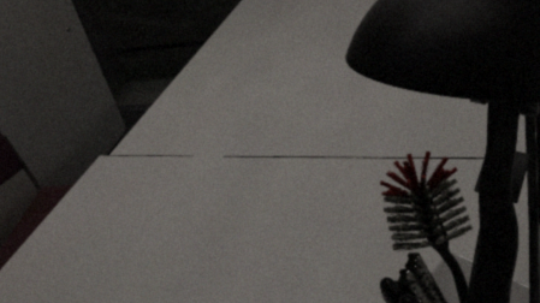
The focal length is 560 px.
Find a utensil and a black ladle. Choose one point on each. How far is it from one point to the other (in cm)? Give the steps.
Utensil: at (426, 196), depth ≈ 48.3 cm
Black ladle: at (431, 33), depth ≈ 15.0 cm
Offset in the image plane ≈ 10.4 cm
Depth offset = 48.3 - 15.0 = 33.3 cm
Total distance = √(offset in the image plane² + depth offset²) = √(10.4² + 33.3²) = 34.9 cm
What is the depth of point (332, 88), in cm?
112.0
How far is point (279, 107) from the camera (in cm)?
109.1
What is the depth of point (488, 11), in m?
0.145
